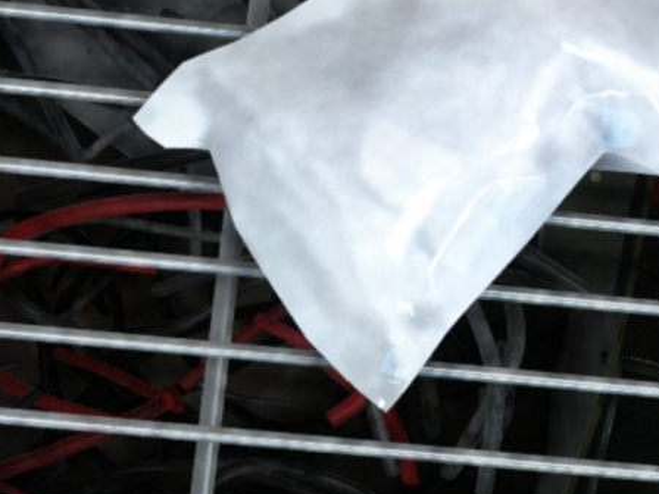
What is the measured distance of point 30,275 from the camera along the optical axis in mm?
565

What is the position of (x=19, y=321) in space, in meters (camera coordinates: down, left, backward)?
(0.027, 0.112, -0.562)

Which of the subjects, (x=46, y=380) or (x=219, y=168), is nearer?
(x=219, y=168)

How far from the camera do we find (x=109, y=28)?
19.19 inches

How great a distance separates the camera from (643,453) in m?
0.686

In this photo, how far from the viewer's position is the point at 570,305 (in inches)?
14.33

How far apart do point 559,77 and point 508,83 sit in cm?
1.1

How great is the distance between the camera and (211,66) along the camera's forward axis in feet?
1.180

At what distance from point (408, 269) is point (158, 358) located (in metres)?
0.243

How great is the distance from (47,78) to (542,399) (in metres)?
0.214

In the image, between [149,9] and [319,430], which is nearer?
[149,9]

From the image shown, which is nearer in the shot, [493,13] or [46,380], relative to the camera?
[493,13]

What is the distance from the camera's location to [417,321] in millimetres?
337

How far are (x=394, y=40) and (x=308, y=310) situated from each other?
6.5 centimetres

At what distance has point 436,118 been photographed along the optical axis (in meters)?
0.333

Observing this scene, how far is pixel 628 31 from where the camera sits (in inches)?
13.01

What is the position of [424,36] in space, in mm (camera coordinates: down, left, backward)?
(-48, -21, -346)
